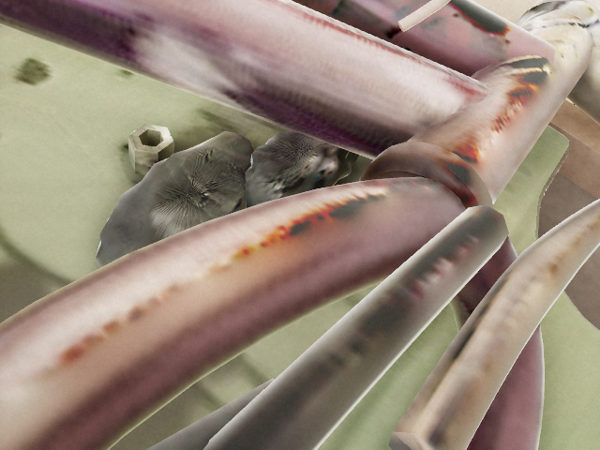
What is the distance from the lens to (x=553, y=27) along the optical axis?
27.1cm

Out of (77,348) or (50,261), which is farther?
(50,261)

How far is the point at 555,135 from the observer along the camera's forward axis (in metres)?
0.31

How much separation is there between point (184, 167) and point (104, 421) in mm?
147

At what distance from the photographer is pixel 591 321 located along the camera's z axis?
11.08 inches

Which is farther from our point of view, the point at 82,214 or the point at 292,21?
the point at 82,214

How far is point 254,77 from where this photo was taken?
0.20 metres

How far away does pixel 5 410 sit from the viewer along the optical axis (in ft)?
0.27

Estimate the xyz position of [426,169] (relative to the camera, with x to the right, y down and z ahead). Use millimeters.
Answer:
(39, -17, 187)

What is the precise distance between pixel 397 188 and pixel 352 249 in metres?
0.03

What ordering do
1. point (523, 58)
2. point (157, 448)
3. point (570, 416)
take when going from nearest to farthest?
point (157, 448) < point (570, 416) < point (523, 58)

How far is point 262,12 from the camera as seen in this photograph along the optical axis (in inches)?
7.73

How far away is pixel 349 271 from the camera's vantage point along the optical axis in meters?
0.14

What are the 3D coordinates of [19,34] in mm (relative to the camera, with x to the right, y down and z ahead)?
(-131, -89, 280)

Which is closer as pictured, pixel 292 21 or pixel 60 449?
pixel 60 449

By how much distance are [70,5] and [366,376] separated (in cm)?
15.1

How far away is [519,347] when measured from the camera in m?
0.15

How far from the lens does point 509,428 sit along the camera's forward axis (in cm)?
18.6

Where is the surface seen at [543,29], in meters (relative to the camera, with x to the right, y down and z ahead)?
(0.109, -0.088, 0.269)

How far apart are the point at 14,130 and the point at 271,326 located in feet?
0.59

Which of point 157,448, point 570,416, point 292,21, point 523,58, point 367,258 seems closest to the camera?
point 157,448

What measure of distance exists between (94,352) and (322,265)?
0.05 metres

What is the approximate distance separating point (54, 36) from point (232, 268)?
12.3cm
